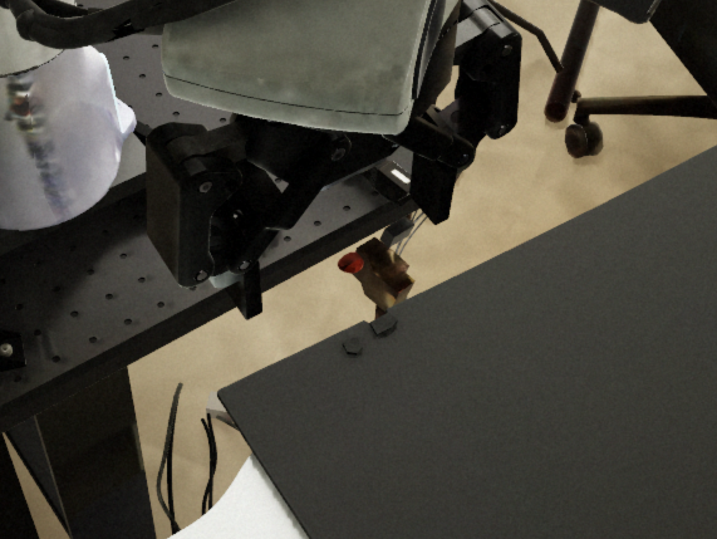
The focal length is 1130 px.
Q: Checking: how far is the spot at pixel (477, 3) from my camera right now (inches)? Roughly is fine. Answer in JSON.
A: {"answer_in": 16}
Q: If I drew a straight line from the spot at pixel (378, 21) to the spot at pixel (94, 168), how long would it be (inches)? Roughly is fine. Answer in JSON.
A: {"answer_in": 25}
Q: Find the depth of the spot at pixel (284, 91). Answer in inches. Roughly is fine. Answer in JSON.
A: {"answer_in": 11}
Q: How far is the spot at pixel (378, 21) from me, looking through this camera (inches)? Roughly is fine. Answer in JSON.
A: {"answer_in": 11}
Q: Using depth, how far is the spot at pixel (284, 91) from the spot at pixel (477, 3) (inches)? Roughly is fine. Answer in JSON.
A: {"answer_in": 6}
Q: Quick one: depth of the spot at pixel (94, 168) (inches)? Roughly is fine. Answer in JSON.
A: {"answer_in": 34}
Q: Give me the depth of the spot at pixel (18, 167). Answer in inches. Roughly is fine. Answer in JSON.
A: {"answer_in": 32}
